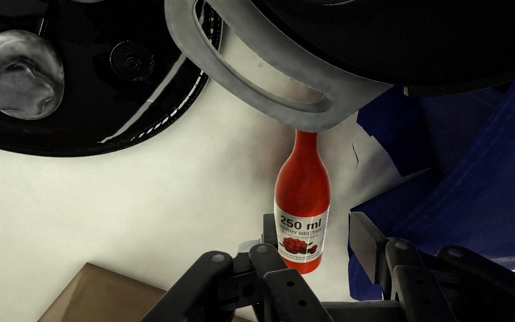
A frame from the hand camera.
Depth aside, aligning with the spot at (198, 196) needs a move of 69 mm to the left and 12 mm up.
The left/right gap between the gripper fingers and the spot at (292, 262) measures 10 mm to the left.
Getting the fingertips onto the spot at (269, 170) requires moving 24 mm to the left, 30 mm up and 17 mm forward.
The remaining forward travel before the fingers are even with the spot at (292, 262) is 7 mm.
The fingertips would draw level with the spot at (198, 196) after a forward move of 17 mm.
